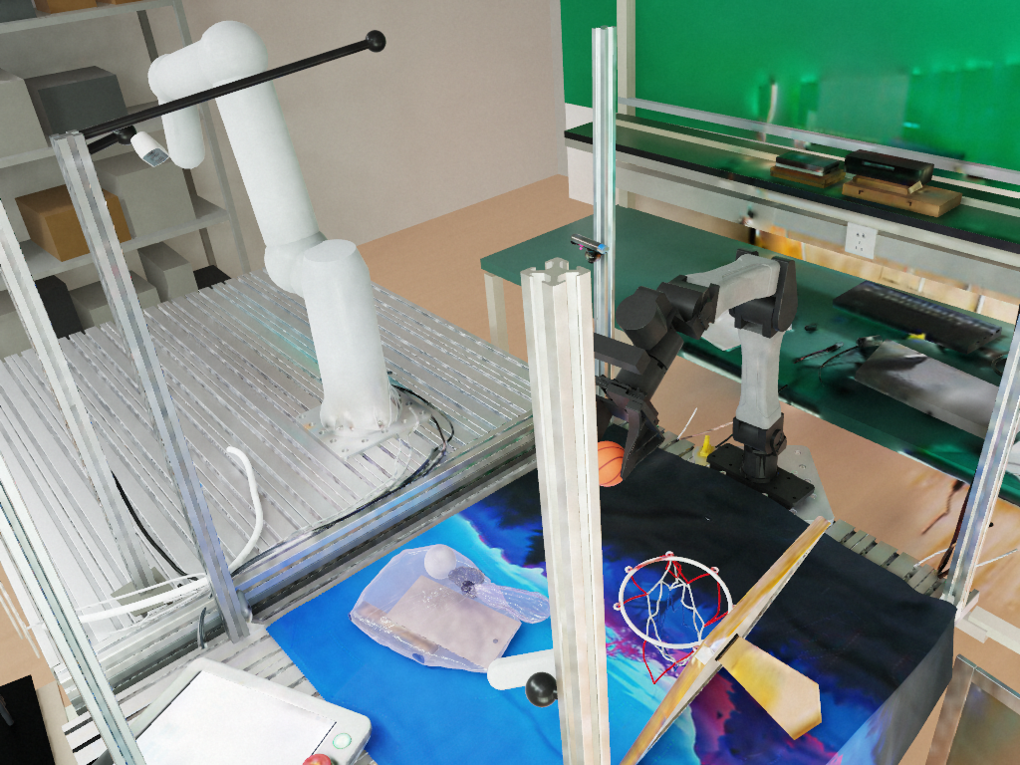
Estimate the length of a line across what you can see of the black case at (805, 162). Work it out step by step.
Actual span ≈ 14.8 cm
Edge pixels: (777, 156), (836, 169)
Span in pixels = √((836 − 777)² + (169 − 156)²) = 60 px
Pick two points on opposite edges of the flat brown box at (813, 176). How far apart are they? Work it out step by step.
Actual span ≈ 17.6 cm
Edge pixels: (770, 175), (843, 178)
Span in pixels = √((843 − 770)² + (178 − 175)²) = 73 px
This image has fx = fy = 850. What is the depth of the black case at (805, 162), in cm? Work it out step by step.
Distance from the camera = focal length × actual span ÷ span in pixels = 850 × 14.8 ÷ 60 = 209.7 cm
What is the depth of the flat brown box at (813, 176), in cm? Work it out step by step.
Distance from the camera = focal length × actual span ÷ span in pixels = 850 × 17.6 ÷ 73 = 204.9 cm
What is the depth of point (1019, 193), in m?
1.99
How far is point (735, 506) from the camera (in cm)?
153.7
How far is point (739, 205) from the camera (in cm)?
248.4
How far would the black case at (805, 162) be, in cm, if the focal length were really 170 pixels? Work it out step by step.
Distance from the camera = focal length × actual span ÷ span in pixels = 170 × 14.8 ÷ 60 = 41.9 cm
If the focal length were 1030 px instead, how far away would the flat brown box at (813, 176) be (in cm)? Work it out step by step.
Distance from the camera = focal length × actual span ÷ span in pixels = 1030 × 17.6 ÷ 73 = 248.3 cm
